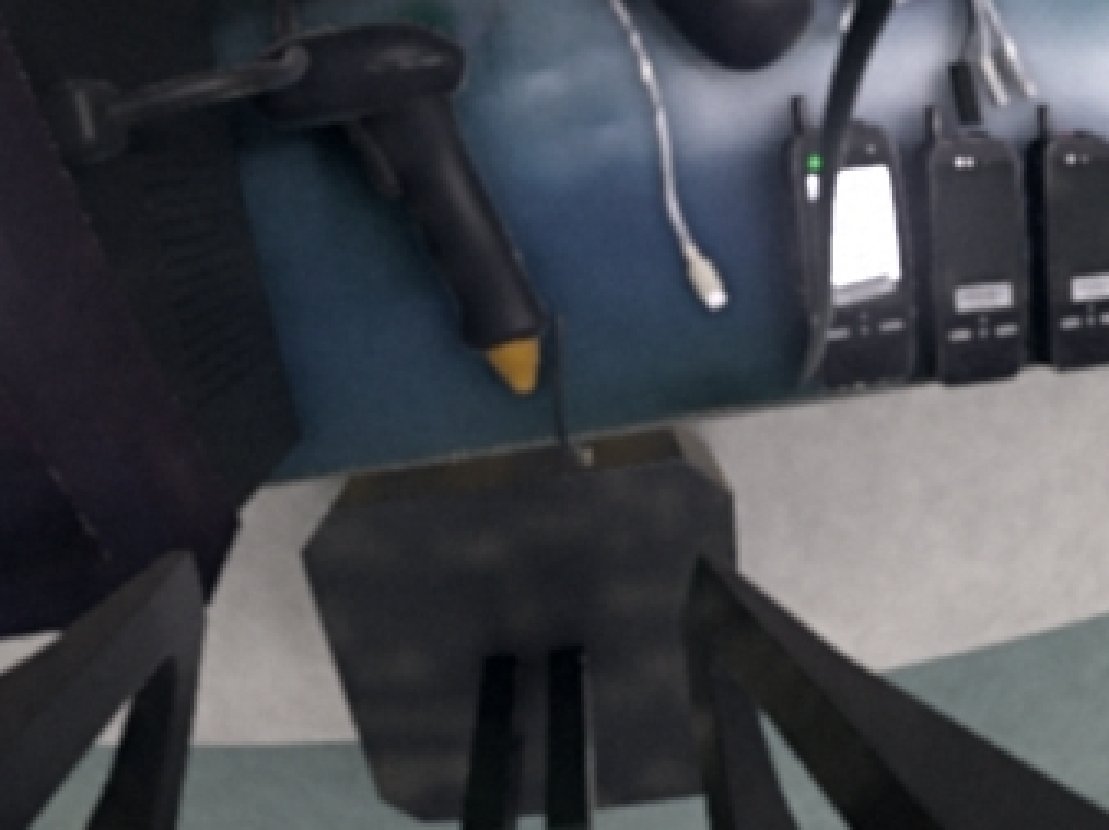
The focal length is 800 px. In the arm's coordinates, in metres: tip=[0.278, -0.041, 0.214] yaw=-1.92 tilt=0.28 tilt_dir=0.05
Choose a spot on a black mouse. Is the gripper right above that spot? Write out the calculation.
Black mouse: pixel (716, 4)
Where the gripper would land: (514, 298)
Offset right in the image ≈ 0.086 m
Offset up in the image ≈ 0.136 m
Image right, in the arm's axes = (cos(yaw), sin(yaw)) = (cos(-1.92), sin(-1.92)) = (-0.342, -0.940)
Image up, in the arm's axes = (-sin(yaw), cos(yaw)) = (0.940, -0.342)
Move = offset right * image right + offset up * image up = 0.086 * (-0.342, -0.940) + 0.136 * (0.940, -0.342) = (0.098, -0.127) m
Goal = tip + move = (0.278, -0.041) + (0.098, -0.127) = (0.376, -0.168) m
Distance to move = sqrt(0.098^2 + (-0.127)^2) = 0.160 m
Lined up (within 0.02 m)? 0.160 >= 0.02, so no
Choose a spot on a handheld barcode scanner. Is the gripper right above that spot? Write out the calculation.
Handheld barcode scanner: pixel (378, 96)
Where the gripper would land: (514, 298)
Offset right in the image ≈ -0.055 m
Offset up in the image ≈ 0.087 m
Image right, in the arm's axes = (cos(yaw), sin(yaw)) = (cos(-1.92), sin(-1.92)) = (-0.342, -0.940)
Image up, in the arm's axes = (-sin(yaw), cos(yaw)) = (0.940, -0.342)
Move = offset right * image right + offset up * image up = -0.055 * (-0.342, -0.940) + 0.087 * (0.940, -0.342) = (0.101, 0.022) m
Goal = tip + move = (0.278, -0.041) + (0.101, 0.022) = (0.379, -0.019) m
Distance to move = sqrt(0.101^2 + 0.022^2) = 0.103 m
Lined up (within 0.02 m)? 0.103 >= 0.02, so no
